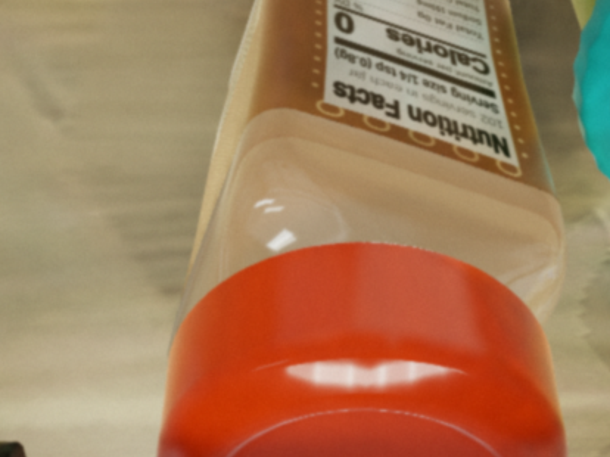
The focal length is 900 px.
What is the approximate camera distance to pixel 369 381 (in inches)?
3.18

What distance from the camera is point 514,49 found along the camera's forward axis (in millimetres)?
139

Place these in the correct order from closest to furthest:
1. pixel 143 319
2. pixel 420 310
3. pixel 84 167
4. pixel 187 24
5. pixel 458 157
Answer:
pixel 420 310, pixel 458 157, pixel 187 24, pixel 84 167, pixel 143 319

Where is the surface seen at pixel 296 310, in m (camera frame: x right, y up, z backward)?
(-0.001, -0.008, -0.085)

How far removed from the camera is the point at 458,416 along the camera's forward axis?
82 mm

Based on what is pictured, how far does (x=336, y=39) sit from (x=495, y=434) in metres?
0.06

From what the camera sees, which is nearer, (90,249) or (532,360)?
(532,360)

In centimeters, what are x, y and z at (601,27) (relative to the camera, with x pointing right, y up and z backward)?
(3.8, 2.6, -11.4)

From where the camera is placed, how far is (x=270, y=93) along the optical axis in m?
0.11

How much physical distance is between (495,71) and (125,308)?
129 millimetres

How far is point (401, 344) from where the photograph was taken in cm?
8.1

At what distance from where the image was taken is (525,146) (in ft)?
0.38

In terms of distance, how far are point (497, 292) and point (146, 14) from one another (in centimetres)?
11.0

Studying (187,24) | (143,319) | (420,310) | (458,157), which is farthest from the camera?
(143,319)

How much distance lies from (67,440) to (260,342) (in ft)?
0.65

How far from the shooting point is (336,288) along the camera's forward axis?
86 mm

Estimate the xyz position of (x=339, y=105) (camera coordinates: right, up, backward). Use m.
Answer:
(0.004, 0.015, -0.108)

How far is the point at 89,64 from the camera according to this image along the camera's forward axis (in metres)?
0.18

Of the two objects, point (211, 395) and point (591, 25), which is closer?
point (211, 395)

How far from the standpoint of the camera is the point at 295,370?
0.08 m

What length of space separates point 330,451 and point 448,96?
5.3 centimetres
